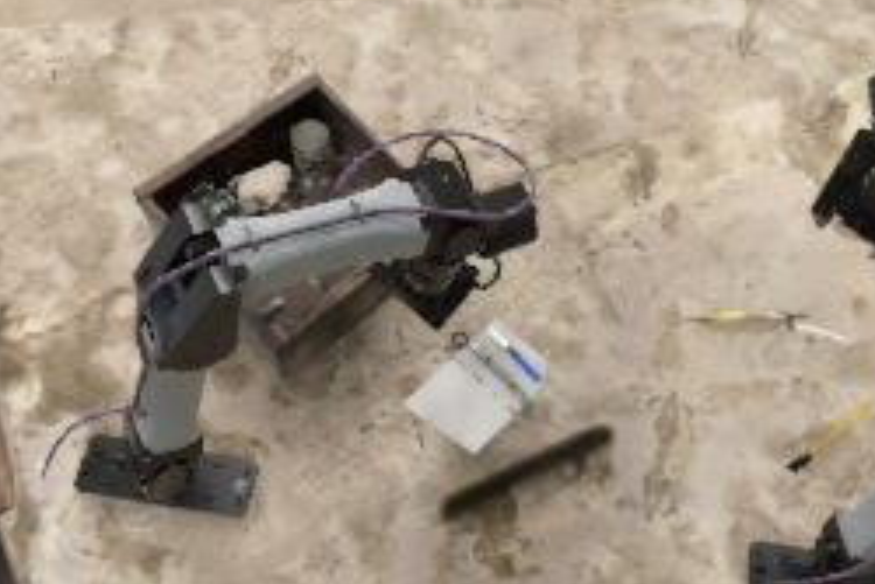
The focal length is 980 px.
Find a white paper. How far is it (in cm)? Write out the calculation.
Position in the image: (488, 410)
Endpoints: (434, 374), (493, 433)
Apparent size = sqrt((493 - 434)^2 + (433 - 374)^2) = 83 px
Real size: about 10.8 cm
Distance = focal length * real size / apparent size = 980 * 10.8 / 83 = 127.5 cm
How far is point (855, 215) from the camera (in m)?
1.003
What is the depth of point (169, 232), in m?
0.820
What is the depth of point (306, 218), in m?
0.847
